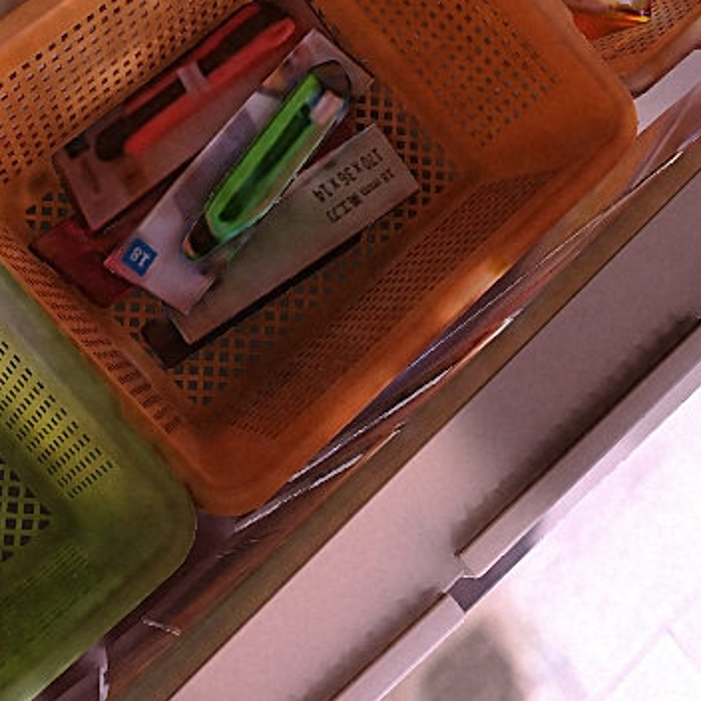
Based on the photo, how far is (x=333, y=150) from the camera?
749 mm

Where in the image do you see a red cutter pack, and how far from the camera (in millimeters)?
[170,138], 707 millimeters

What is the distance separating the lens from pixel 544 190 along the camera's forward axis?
66.9 cm

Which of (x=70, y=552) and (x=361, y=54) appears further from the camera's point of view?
(x=361, y=54)

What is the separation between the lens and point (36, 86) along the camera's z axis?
632mm

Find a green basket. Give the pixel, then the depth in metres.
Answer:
[58, 449], 0.619 metres

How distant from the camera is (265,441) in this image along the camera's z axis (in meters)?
0.62

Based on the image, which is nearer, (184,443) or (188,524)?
(188,524)

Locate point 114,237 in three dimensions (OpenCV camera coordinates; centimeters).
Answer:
(-15.1, -7.2, 69.6)

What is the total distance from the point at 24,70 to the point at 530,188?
31.0 cm

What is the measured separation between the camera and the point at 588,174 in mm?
664

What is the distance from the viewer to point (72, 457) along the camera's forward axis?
61.2 centimetres

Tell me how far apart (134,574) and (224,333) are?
20.5cm

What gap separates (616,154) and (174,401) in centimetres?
31.8

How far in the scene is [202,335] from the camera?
69.3cm

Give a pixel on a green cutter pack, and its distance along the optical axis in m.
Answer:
(178, 222), 0.698 m

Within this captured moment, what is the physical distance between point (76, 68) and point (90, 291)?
13.5 cm

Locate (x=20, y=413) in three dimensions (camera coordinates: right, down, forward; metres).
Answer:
(-0.192, 0.037, 0.626)

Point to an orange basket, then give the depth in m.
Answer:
(353,357), 0.639 m

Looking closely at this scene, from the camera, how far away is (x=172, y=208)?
697mm

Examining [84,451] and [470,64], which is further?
[470,64]
